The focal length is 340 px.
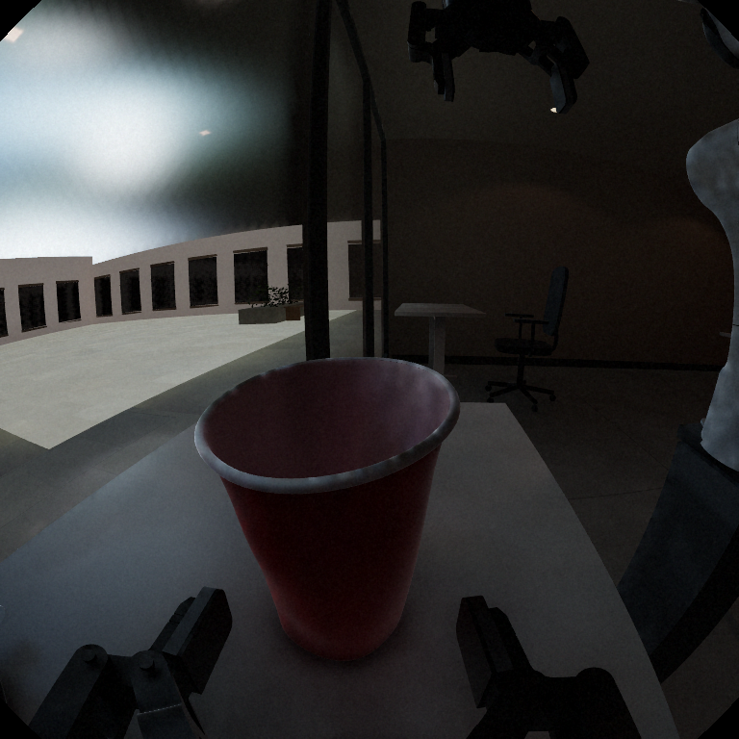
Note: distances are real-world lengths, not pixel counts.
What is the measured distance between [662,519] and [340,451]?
0.437 m

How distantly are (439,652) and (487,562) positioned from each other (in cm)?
7.2

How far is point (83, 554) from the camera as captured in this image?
150mm

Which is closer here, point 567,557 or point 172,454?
point 567,557

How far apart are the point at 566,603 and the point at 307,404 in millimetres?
179

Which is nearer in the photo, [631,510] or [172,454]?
[172,454]

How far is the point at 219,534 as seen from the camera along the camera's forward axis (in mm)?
201

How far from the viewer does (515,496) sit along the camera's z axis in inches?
9.49

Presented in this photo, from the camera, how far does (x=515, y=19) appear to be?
14.6 cm

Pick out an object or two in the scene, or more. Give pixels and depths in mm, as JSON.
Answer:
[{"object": "red cup", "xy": [317, 512], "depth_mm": 81}]

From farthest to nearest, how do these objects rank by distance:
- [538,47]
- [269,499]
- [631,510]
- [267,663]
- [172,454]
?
[631,510], [172,454], [538,47], [267,663], [269,499]

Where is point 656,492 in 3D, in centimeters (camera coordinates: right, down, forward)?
(143.1, 61.1, 119.1)

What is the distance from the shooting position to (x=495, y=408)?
43.8cm

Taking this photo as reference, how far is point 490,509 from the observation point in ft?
0.751

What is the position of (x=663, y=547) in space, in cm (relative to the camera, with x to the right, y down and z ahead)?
(37.3, 22.5, 27.4)

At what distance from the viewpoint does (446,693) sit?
96 mm

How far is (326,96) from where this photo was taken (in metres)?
1.037

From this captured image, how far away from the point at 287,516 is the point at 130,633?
145 millimetres
